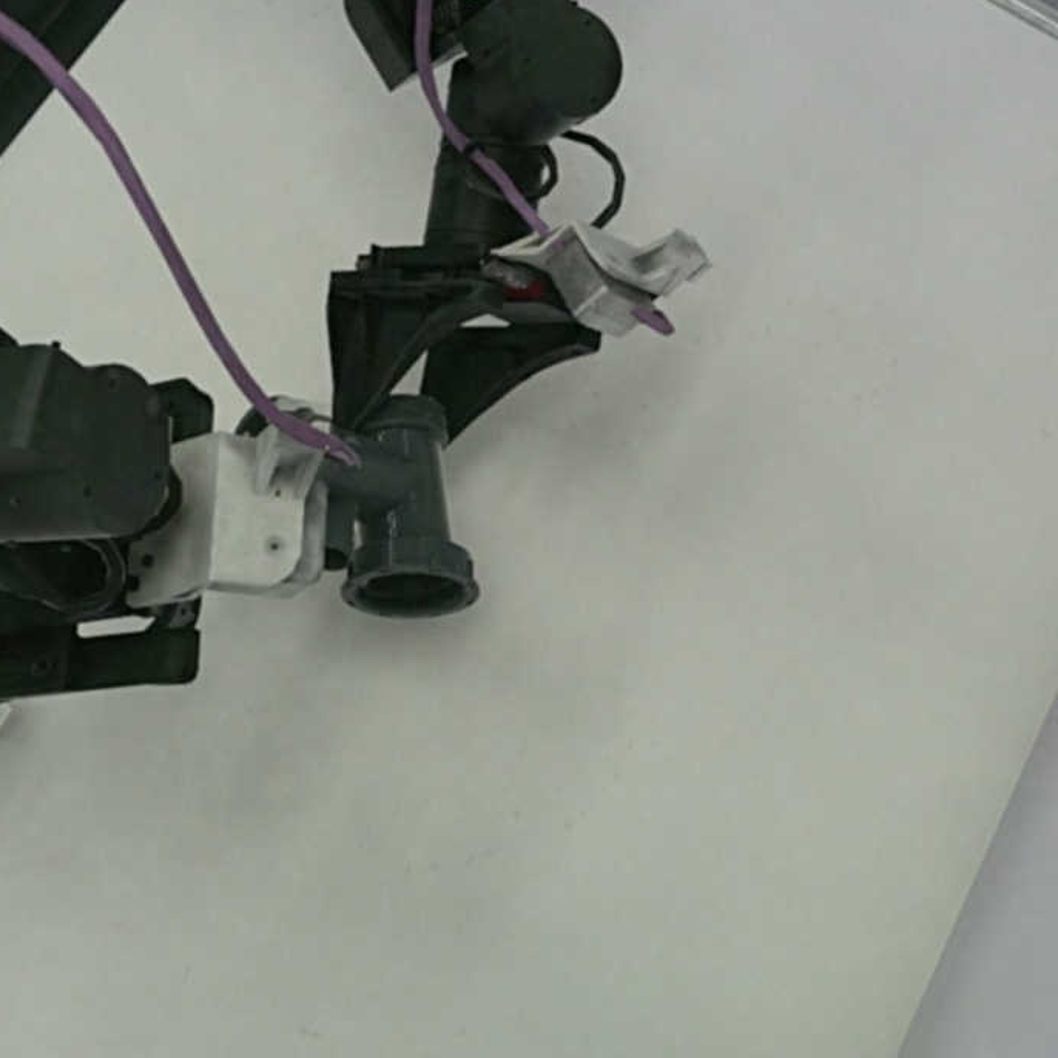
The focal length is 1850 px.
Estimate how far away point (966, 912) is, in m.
1.027
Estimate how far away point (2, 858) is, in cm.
95.5
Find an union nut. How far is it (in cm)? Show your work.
Pixel: (424, 549)
Edge pixels: (347, 576), (473, 576)
Size in pixels = 473 - 347 = 126 px
Real size ≈ 6.3 cm
Distance from the camera = focal length × real size / size in pixels = 1850 × 6.3 / 126 = 92.5 cm
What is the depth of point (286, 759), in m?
0.999
